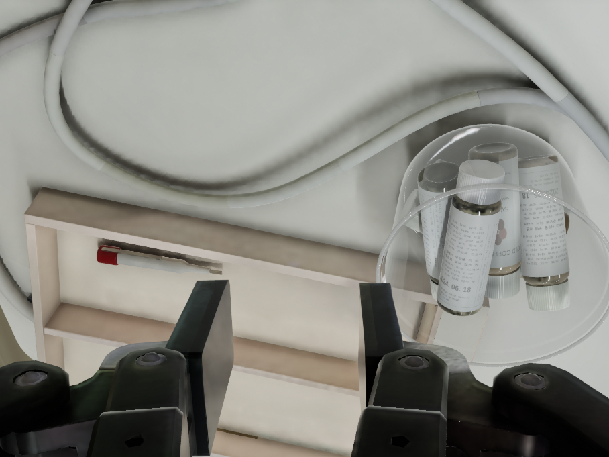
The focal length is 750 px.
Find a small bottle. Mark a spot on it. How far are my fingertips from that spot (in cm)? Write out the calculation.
Where the fingertips would meet: pixel (294, 321), depth ≈ 17.2 cm
Small bottle: pixel (467, 271), depth ≈ 36.6 cm
Forward = object depth - fingertip depth = 36.6 - 17.2 = 19.4 cm
Right of the fingertips ≈ 7.5 cm
Down from the fingertips ≈ -0.8 cm
Total distance = √(forward² + right² + down²) = √(19.4² + 7.5² + (-0.8)²) = 20.8 cm
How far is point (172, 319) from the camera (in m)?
0.506
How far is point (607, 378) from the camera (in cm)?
49.6
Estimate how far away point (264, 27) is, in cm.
37.2
